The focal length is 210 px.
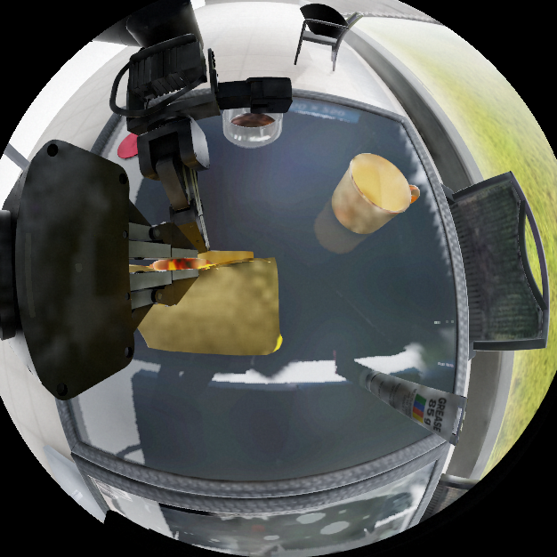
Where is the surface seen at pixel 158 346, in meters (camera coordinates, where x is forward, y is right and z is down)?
(0.215, -0.145, 0.083)

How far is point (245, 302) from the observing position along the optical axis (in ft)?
0.57

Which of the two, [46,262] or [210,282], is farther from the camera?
[210,282]

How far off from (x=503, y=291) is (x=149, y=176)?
762mm

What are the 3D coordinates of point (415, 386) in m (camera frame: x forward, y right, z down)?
(0.166, 0.144, 0.114)

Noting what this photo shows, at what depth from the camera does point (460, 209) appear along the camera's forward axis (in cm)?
44.9

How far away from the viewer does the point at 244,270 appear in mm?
158

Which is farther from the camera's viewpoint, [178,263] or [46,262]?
[178,263]

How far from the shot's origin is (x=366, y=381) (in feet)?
0.82

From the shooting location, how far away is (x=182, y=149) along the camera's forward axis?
0.14m

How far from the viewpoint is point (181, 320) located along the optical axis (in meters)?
0.19

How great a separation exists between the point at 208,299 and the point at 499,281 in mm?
689

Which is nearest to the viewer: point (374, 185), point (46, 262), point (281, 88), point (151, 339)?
point (46, 262)

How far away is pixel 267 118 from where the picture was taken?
11.95 inches

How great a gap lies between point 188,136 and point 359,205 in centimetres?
20.0

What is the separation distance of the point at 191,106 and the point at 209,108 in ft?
0.07

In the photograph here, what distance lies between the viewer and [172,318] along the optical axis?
0.18m
